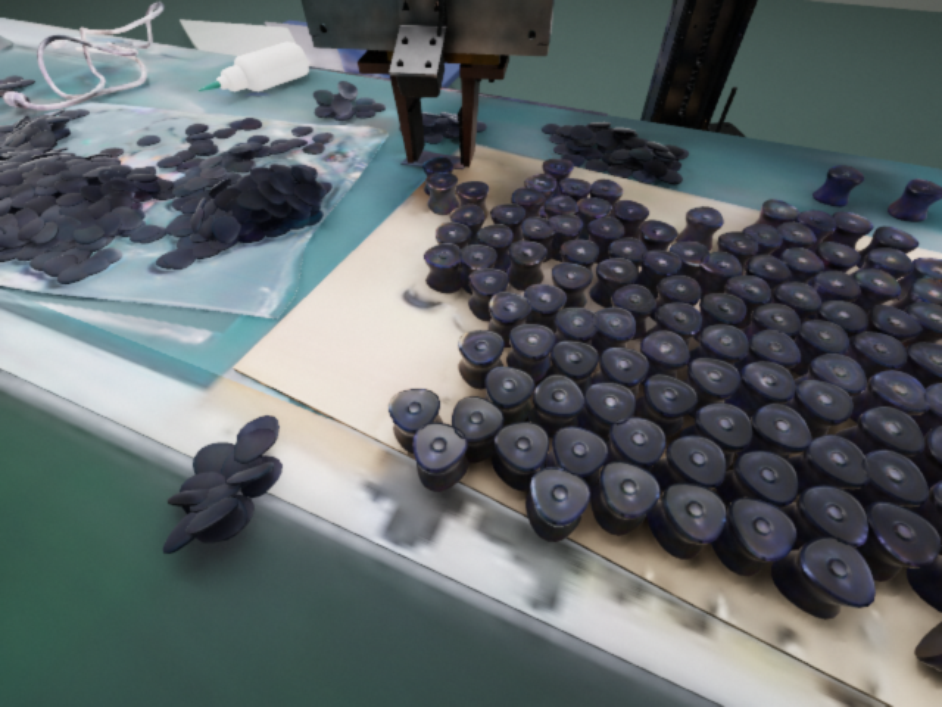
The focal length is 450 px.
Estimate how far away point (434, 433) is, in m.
0.190
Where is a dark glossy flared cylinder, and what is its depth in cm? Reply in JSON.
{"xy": [486, 258], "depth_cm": 26.4}
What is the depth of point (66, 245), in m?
0.306
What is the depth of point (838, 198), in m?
0.334
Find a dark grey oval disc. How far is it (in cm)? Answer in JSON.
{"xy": [186, 199], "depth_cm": 34.1}
